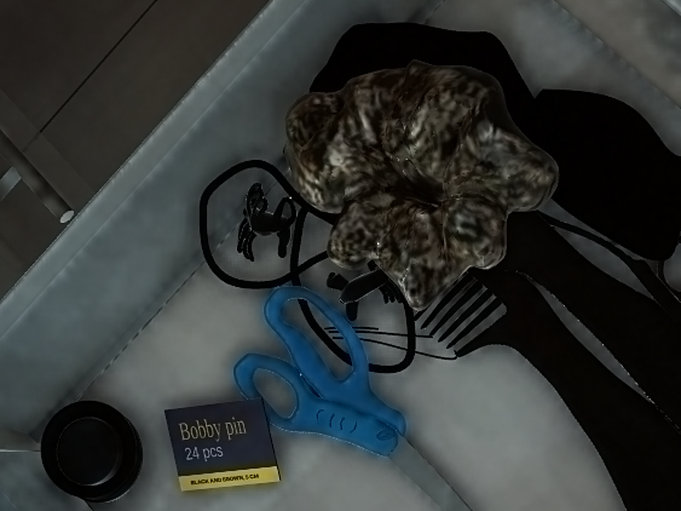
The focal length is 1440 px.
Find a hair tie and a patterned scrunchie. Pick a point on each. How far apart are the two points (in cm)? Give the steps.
Hair tie: pixel (303, 204), depth ≈ 65.9 cm
Patterned scrunchie: pixel (442, 197), depth ≈ 63.0 cm
Difference across the image ≈ 6.1 cm
Depth difference = 65.9 - 63.0 = 2.9 cm
Total distance = sqrt(difference across the image^2 + depth difference^2) = sqrt(6.1^2 + 2.9^2) = 6.8 cm
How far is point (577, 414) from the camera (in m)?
0.614
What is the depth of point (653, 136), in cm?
61.7
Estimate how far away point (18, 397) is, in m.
0.678
